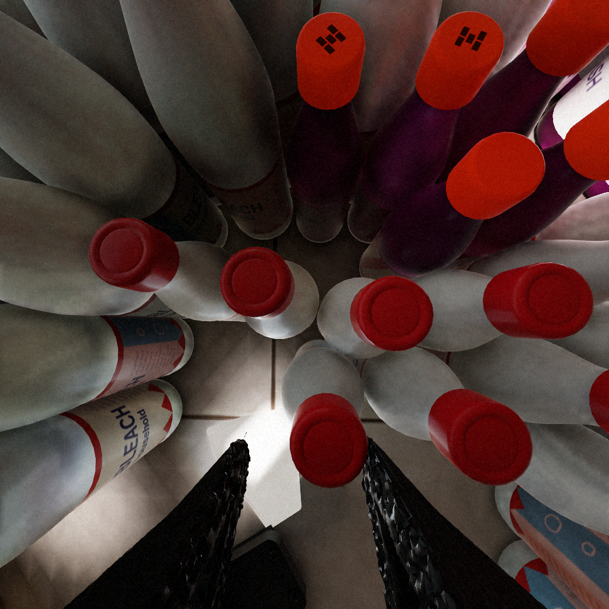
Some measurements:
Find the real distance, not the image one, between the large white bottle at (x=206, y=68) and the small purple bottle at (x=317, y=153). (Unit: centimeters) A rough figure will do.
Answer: Roughly 6 centimeters.
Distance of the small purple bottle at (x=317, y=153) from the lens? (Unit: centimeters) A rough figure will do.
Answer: Roughly 13 centimeters.
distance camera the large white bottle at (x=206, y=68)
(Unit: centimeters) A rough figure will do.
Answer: Roughly 9 centimeters.
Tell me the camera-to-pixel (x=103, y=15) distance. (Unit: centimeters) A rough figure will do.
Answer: Roughly 11 centimeters.
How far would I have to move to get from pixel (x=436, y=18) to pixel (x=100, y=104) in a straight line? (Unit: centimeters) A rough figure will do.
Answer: Roughly 17 centimeters.
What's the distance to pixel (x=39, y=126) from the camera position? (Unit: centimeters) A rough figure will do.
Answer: Roughly 10 centimeters.
